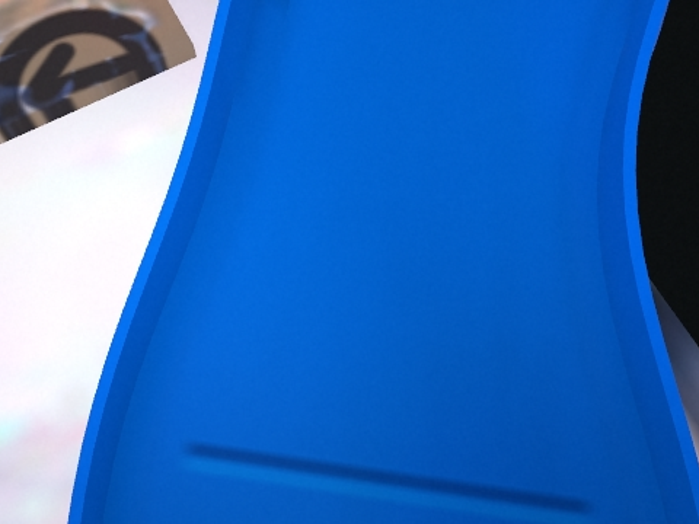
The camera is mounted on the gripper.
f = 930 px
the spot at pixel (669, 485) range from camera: 0.127 m.
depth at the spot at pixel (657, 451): 0.129 m.
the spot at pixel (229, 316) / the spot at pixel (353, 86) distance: 0.042 m.
